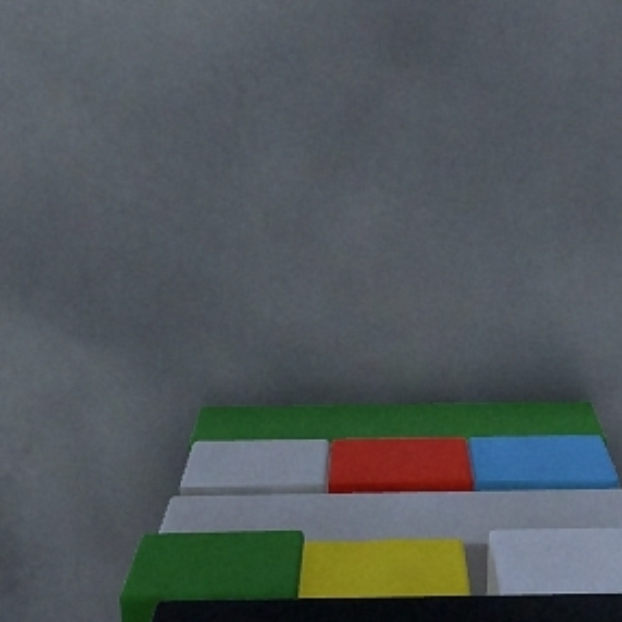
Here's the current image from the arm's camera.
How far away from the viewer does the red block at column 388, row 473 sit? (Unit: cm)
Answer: 12 centimetres.
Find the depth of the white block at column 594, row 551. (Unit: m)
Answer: 0.10 metres.
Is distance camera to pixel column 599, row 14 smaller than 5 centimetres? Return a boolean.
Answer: False
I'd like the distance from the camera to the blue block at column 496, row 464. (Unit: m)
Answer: 0.12 metres.
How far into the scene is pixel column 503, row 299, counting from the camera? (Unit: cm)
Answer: 13 centimetres.
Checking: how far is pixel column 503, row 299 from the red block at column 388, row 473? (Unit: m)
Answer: 0.03 metres.
